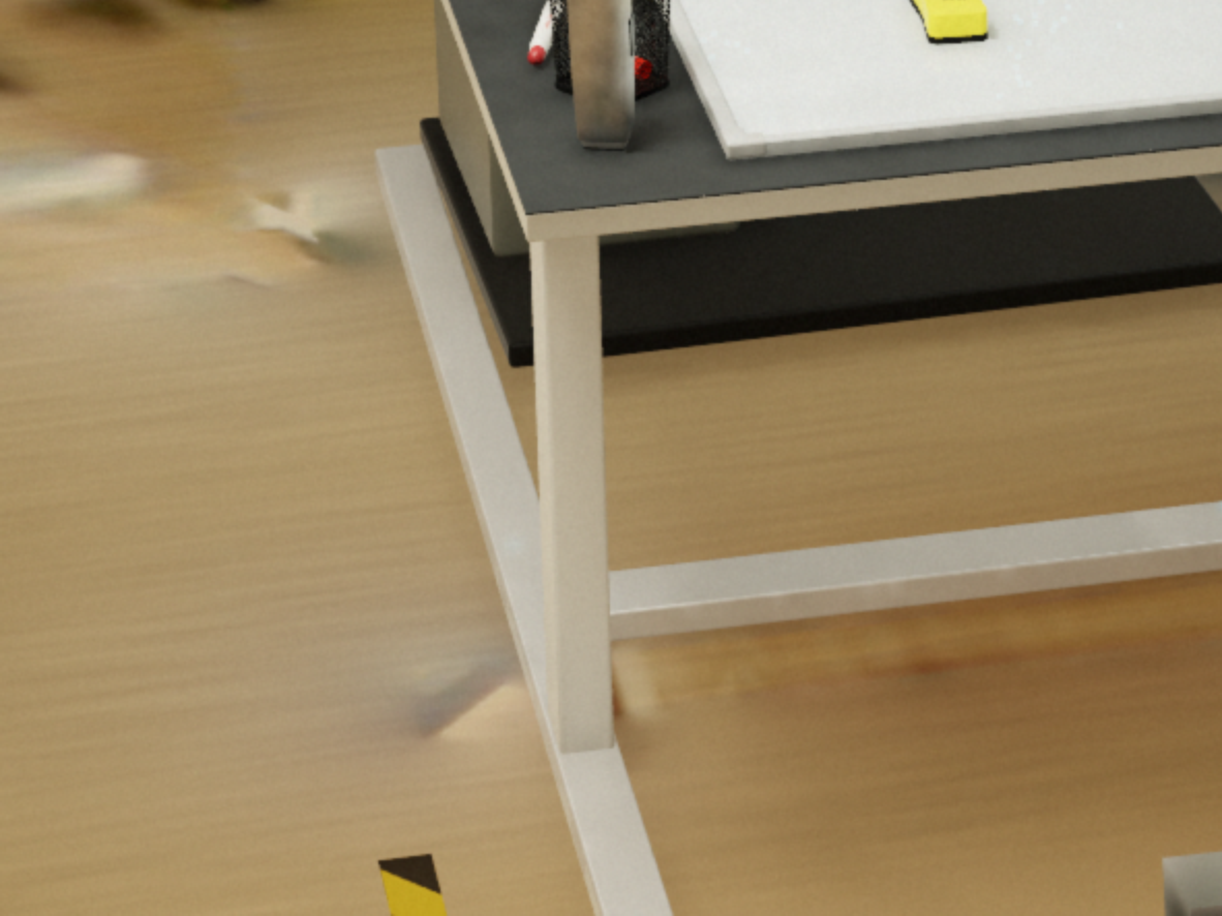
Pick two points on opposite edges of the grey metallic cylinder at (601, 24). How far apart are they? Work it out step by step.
True size ≈ 5.2 cm
Opposite edges: (569, 27), (634, 22)
Size in the image = √((634 - 569)² + (27 - 22)²) = 65 px
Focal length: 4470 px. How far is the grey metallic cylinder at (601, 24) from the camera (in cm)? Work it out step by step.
Depth = focal length · true size / size in the image = 4470 · 5.2 / 65 = 357.6 cm
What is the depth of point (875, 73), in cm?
371.0
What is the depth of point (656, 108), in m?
3.673
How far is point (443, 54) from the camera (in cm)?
516.9
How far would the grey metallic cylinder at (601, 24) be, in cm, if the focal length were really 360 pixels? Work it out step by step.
Depth = focal length · true size / size in the image = 360 · 5.2 / 65 = 28.8 cm
